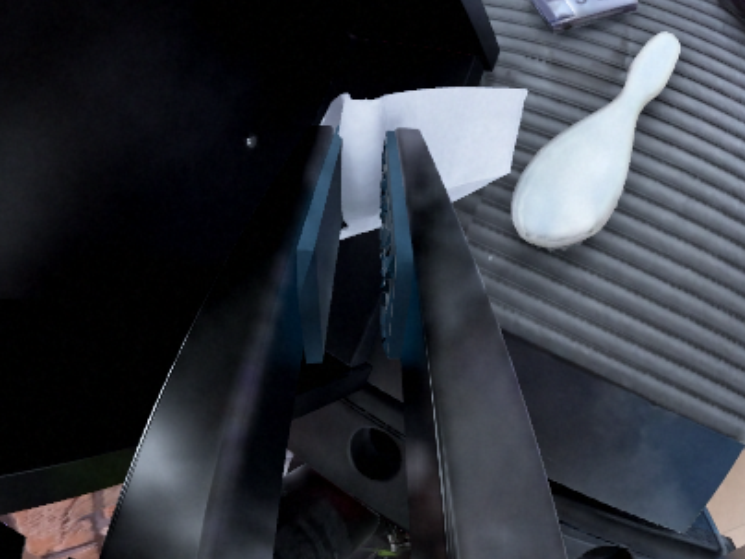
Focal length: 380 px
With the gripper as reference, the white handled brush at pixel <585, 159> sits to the right.
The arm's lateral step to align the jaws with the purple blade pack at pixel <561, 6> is 0.101m right.
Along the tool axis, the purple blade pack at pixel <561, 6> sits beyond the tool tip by 0.117m.
